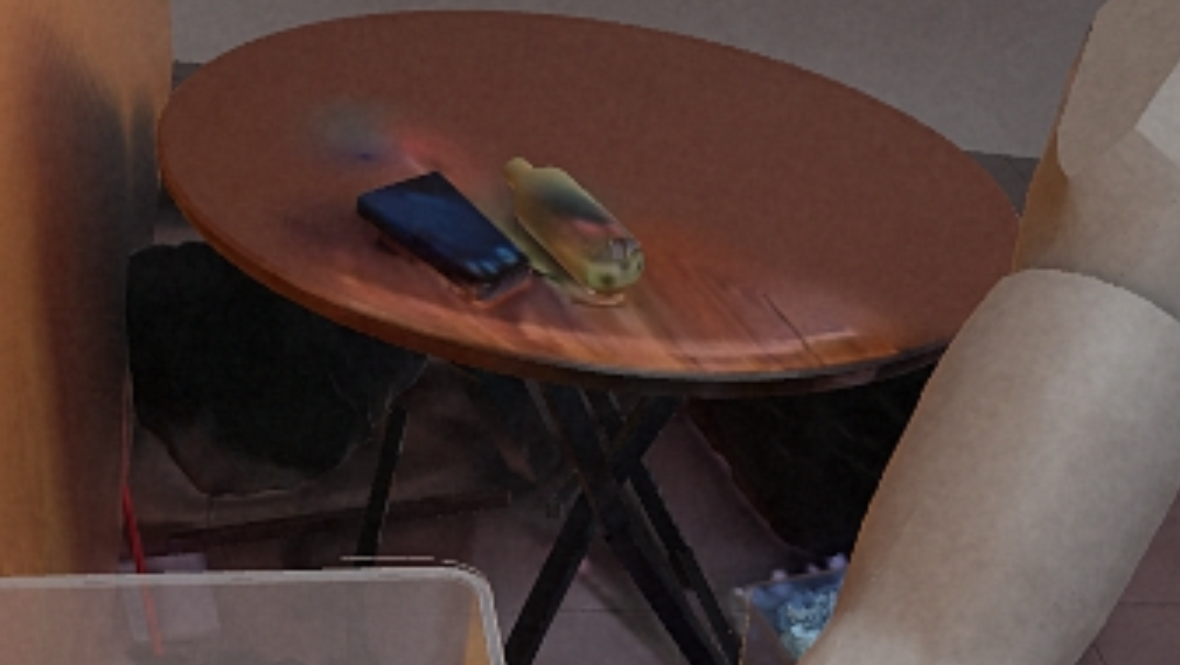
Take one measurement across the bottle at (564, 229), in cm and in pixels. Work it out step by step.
Physical size ~ 4.9 cm
Edge pixels: (546, 248), (595, 199)
Size in pixels = sqrt((595 - 546)**2 + (248 - 199)**2) = 69 px
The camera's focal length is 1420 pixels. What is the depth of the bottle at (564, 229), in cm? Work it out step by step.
Depth = focal length * physical size / size in pixels = 1420 * 4.9 / 69 = 100.8 cm
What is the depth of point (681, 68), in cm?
143.1
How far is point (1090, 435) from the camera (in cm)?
51.2
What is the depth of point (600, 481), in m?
1.400
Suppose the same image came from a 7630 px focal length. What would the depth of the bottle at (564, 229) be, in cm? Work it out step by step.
Depth = focal length * physical size / size in pixels = 7630 * 4.9 / 69 = 541.8 cm
